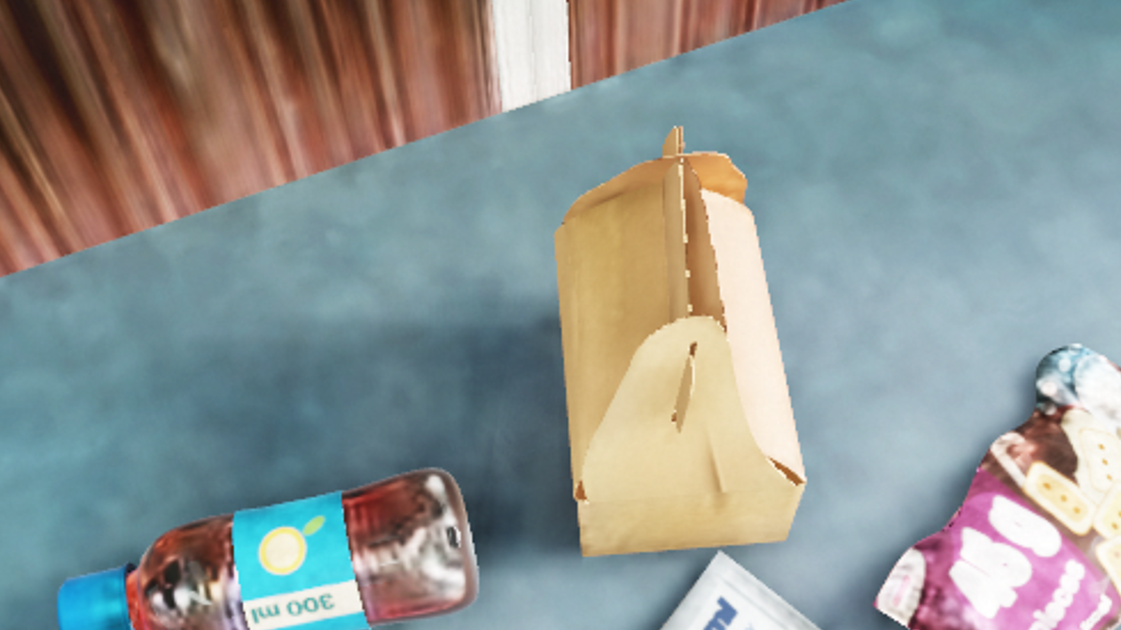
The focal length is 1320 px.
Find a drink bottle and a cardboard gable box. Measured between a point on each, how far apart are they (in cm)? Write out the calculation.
Drink bottle: pixel (241, 596), depth ≈ 48.5 cm
Cardboard gable box: pixel (704, 477), depth ≈ 47.9 cm
Gap across the image ≈ 17.5 cm
Depth gap = 48.5 − 47.9 = 0.6 cm
Straight-line distance = √(gap across the image² + depth gap²) = √(17.5² + 0.6²) = 17.5 cm
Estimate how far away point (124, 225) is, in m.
0.940
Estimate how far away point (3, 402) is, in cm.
60.8
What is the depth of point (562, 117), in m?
0.667
